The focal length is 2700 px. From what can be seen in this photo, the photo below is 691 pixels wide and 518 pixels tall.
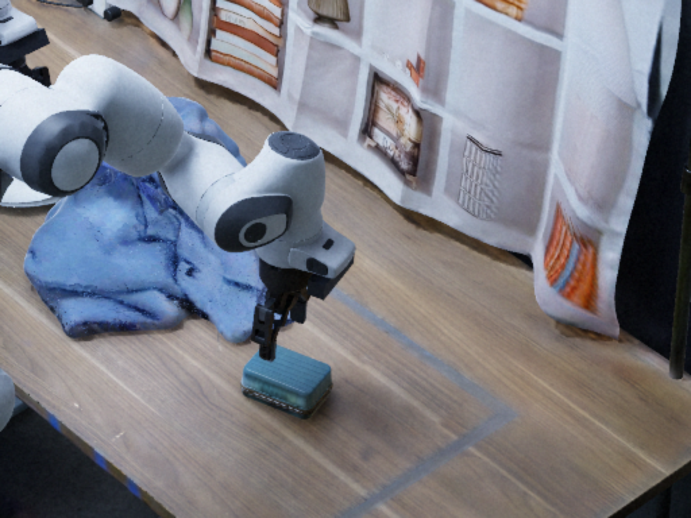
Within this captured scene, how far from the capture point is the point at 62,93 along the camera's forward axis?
3.190 meters

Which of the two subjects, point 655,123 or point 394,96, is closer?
point 655,123

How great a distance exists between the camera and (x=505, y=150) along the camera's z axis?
12.640ft

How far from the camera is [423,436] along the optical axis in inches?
145.88

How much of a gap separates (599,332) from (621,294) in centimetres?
10.7

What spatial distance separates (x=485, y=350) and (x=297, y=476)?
14.98 inches

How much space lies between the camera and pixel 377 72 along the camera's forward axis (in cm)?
401.0

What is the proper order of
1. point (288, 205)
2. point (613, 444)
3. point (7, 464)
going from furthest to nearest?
1. point (7, 464)
2. point (613, 444)
3. point (288, 205)

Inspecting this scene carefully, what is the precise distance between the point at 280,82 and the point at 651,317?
2.313 ft

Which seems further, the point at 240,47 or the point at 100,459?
the point at 240,47

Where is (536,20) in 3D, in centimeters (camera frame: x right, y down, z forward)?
(26.2, -32.7, 370.0)

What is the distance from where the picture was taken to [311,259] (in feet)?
11.611

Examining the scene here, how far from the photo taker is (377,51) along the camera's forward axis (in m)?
3.992

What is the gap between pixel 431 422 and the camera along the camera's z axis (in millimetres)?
3727

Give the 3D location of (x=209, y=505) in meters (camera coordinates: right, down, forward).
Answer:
(-0.180, 0.327, 3.581)

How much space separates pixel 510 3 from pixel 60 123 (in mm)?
846

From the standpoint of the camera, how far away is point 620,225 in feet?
12.225
